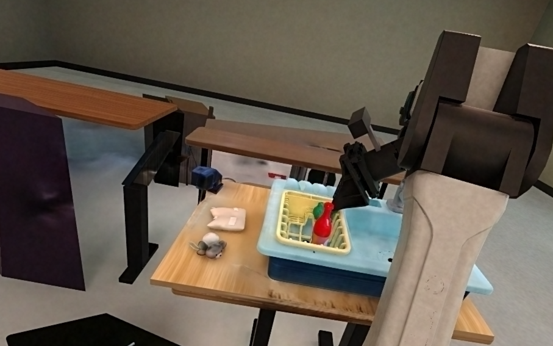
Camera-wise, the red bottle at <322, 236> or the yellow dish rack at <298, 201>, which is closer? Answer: the red bottle
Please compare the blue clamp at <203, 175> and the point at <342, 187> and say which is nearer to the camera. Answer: the point at <342, 187>
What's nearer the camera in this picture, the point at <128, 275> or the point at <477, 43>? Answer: the point at <477, 43>
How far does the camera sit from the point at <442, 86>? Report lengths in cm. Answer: 22.3cm
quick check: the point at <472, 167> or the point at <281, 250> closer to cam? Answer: the point at <472, 167>
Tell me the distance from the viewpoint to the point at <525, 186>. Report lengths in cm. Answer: 20.4cm
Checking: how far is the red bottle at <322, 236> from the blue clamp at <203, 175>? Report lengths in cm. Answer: 31.8cm
